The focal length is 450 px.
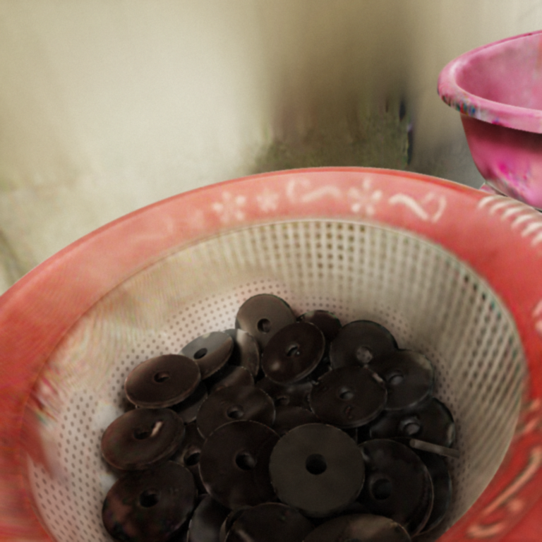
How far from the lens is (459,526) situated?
8.8 cm

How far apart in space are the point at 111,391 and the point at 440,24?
0.778 m

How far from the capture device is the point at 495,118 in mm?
253

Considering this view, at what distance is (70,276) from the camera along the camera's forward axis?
0.178m

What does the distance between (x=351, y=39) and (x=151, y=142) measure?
0.318 meters

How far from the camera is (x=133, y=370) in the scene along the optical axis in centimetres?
19.1

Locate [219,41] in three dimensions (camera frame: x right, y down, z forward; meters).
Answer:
(-0.045, -0.198, 0.387)

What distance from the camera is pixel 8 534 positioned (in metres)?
0.097

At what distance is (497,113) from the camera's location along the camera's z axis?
25.2cm

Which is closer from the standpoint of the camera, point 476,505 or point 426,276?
point 476,505

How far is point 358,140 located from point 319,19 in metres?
0.173

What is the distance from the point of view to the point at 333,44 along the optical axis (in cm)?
51.5

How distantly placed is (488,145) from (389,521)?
0.819 ft

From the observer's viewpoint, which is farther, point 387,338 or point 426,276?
point 387,338

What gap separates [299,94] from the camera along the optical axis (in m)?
0.489

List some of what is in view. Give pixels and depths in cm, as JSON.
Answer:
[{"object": "dark round disc", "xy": [159, 372], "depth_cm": 18.9}]

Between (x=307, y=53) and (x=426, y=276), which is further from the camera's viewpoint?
(x=307, y=53)

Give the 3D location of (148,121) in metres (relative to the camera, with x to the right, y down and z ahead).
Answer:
(-0.096, -0.117, 0.352)
